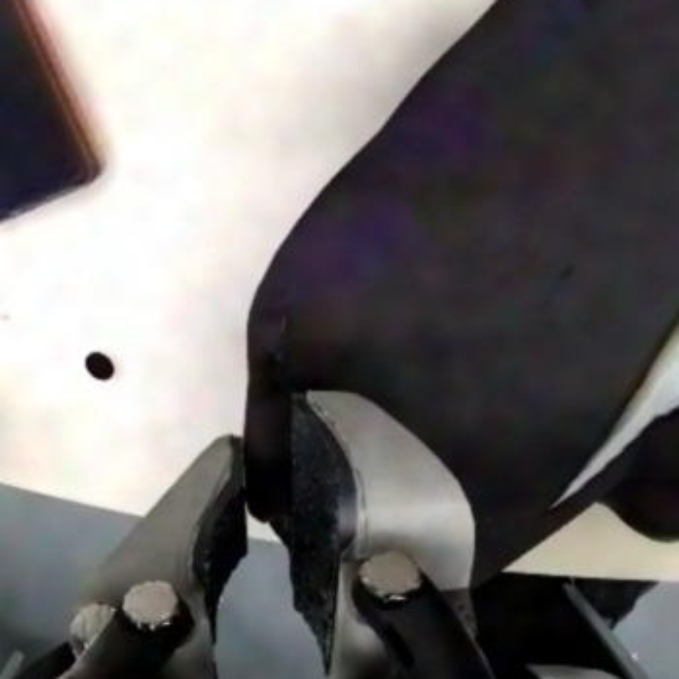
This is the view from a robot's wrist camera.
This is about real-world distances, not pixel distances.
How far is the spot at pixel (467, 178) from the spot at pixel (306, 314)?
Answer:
4.0 cm.
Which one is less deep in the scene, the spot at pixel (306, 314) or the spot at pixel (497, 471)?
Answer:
The spot at pixel (306, 314).
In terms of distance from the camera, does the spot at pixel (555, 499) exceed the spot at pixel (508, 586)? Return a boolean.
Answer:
False
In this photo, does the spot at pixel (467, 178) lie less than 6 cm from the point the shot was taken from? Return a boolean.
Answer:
False
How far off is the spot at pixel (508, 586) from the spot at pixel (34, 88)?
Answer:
63.1 cm.
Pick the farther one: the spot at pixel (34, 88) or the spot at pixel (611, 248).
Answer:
The spot at pixel (34, 88).
